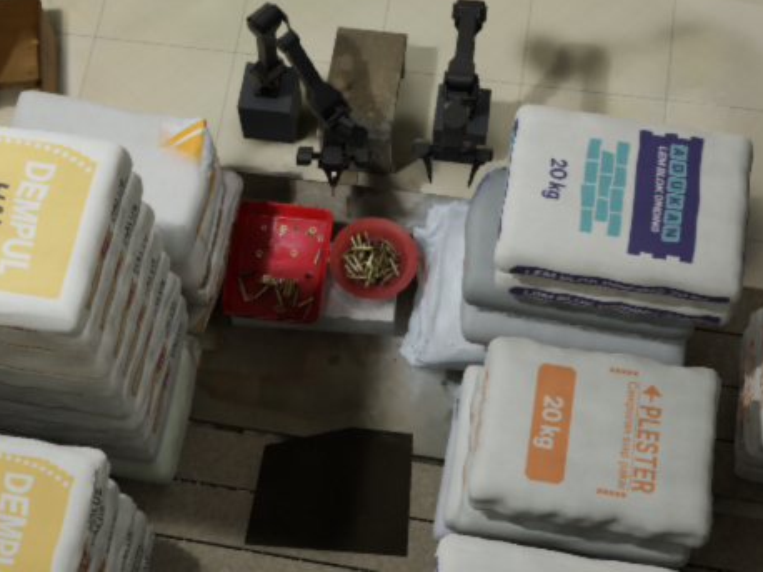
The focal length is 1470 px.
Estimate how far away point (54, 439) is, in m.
3.253
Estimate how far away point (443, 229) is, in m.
3.639
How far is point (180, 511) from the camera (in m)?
3.497
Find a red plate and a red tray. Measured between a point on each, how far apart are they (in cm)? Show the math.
Red plate: pixel (398, 237), depth: about 366.7 cm
Red tray: pixel (270, 212), depth: about 372.0 cm
Gap in the image plane: about 33.0 cm
Depth gap = 372.0 - 366.7 = 5.3 cm
Straight-line distance = sqrt(gap in the image plane^2 + depth gap^2) = sqrt(33.0^2 + 5.3^2) = 33.4 cm
